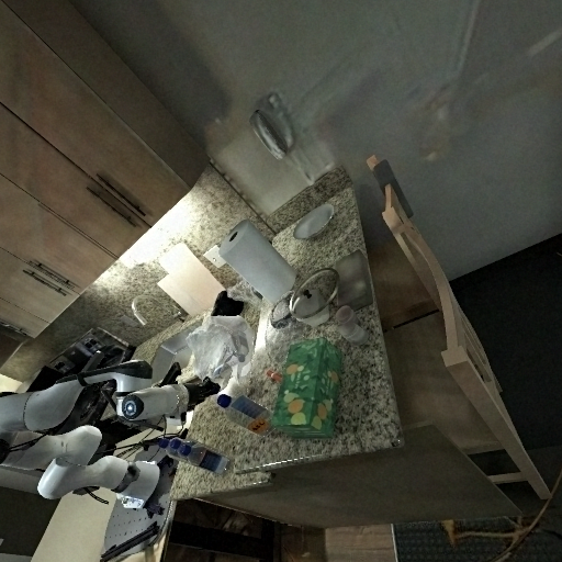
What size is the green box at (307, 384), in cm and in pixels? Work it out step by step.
True size ≈ 24.6 cm
Edge pixels: (300, 438), (313, 339)
Size in pixels = √((313 - 300)² + (438 - 339)²) = 100 px
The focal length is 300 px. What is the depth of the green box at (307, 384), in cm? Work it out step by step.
Distance = focal length × true size / size in pixels = 300 × 24.6 / 100 = 73.8 cm
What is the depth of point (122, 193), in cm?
116.9
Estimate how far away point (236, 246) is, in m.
1.034
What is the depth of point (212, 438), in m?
1.157
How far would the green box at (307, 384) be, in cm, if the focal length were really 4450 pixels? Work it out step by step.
Distance = focal length × true size / size in pixels = 4450 × 24.6 / 100 = 1094.7 cm
